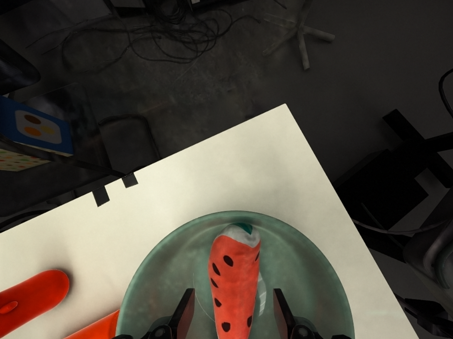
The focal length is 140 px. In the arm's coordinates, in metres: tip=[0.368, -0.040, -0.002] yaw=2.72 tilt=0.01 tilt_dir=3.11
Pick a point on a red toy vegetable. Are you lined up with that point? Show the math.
Red toy vegetable: at (22, 302)
Going straight down, the gripper lands at: (234, 267)
Offset right in the picture ≈ -0.212 m
Offset up in the picture ≈ -0.017 m
Picture right, in the arm's axes = (cos(yaw), sin(yaw)) = (cos(2.72), sin(2.72)) = (-0.912, 0.409)
Picture up, in the arm's axes = (-sin(yaw), cos(yaw)) = (-0.409, -0.912)
Move = offset right × picture right + offset up × picture up = -0.212 × (-0.912, 0.409) + (-0.017) × (-0.409, -0.912) = (0.200, -0.071) m
Target = tip + move = (0.368, -0.040) + (0.200, -0.071) = (0.568, -0.111) m
Distance to move = √(0.200² + (-0.071)²) = 0.212 m
Lined up (within 0.02 m)? 0.212 ≥ 0.02, so no
